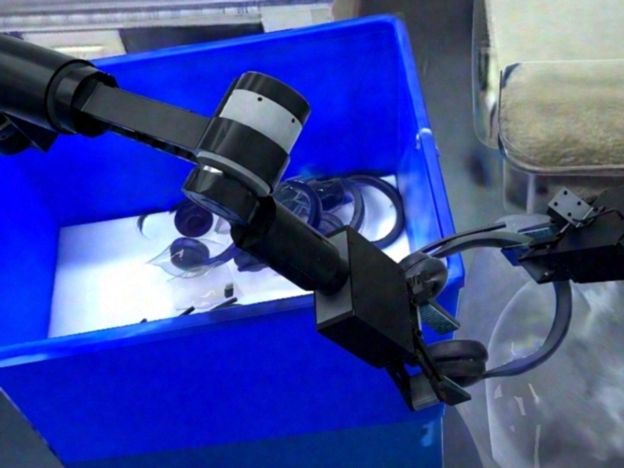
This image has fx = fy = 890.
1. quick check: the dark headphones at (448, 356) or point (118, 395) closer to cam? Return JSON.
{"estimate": "dark headphones at (448, 356)"}
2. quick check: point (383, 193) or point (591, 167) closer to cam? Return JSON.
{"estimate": "point (591, 167)"}
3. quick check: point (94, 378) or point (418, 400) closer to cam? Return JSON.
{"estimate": "point (418, 400)"}
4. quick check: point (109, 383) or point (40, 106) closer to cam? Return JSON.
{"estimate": "point (40, 106)"}
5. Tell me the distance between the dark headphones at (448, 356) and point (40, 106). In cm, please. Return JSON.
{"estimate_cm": 44.4}
